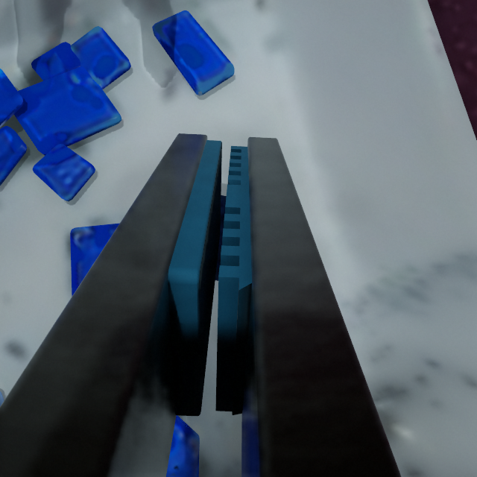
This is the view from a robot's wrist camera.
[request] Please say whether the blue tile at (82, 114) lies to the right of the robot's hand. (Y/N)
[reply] N
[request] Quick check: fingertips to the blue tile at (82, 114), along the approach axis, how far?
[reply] 16mm
